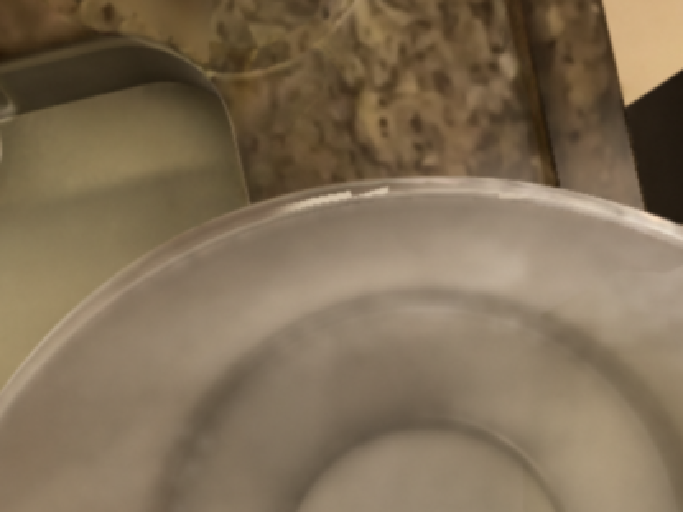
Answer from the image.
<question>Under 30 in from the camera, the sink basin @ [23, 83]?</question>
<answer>yep</answer>
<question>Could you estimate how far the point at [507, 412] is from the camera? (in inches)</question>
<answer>7.3</answer>
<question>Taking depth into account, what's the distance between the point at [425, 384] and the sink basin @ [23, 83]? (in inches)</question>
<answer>12.5</answer>
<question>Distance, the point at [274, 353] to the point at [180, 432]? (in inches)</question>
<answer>1.2</answer>
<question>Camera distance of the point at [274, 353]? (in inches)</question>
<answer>7.4</answer>
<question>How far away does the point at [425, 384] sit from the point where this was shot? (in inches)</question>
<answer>7.3</answer>
